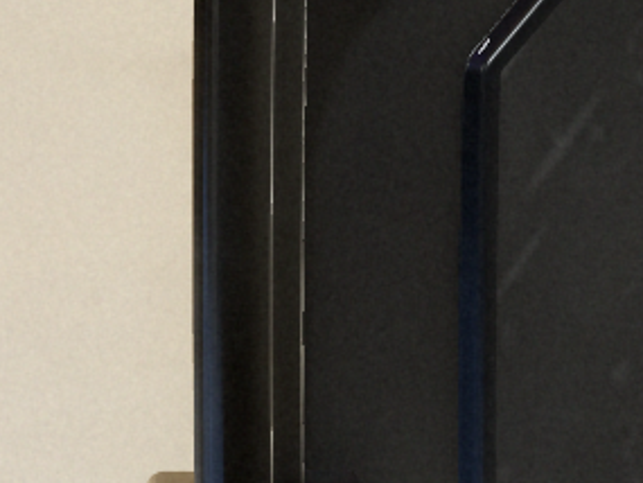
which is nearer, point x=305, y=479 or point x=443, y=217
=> Point x=305, y=479
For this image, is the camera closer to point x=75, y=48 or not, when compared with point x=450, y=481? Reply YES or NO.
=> NO
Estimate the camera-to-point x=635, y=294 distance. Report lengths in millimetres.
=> Roughly 180 millimeters
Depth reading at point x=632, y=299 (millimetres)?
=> Roughly 180 millimeters
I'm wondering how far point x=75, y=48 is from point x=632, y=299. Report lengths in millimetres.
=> Roughly 93 millimeters
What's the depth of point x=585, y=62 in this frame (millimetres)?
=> Roughly 174 millimeters
